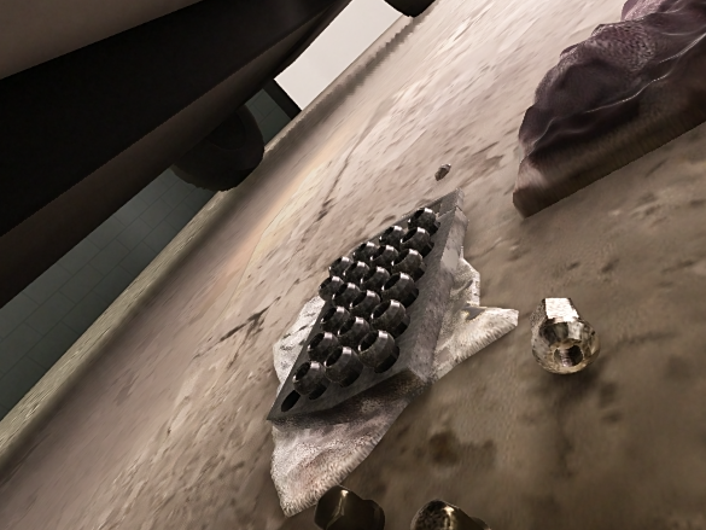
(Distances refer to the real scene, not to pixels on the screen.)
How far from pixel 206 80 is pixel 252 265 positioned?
0.842 m

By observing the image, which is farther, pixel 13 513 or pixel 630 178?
pixel 13 513

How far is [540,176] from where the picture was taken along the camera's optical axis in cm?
30.4

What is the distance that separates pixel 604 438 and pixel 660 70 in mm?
225

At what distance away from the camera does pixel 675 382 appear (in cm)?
16.7

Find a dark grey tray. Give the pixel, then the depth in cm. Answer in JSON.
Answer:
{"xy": [338, 405], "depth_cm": 27.2}

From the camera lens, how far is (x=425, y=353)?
0.867 ft

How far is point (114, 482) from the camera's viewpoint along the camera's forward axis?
54.0cm

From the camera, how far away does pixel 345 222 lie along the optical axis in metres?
0.637

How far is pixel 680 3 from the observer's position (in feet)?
1.066

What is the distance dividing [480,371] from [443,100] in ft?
1.919

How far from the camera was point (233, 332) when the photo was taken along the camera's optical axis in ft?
2.101

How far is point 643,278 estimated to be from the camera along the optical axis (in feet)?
0.693

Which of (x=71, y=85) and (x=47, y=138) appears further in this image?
(x=71, y=85)

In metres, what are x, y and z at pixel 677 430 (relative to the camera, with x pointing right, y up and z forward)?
(0.102, -0.052, 0.154)

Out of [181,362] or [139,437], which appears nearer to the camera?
[139,437]

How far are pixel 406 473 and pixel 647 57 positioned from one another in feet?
0.917

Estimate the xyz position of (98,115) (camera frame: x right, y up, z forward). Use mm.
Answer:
(-571, 334, 1137)
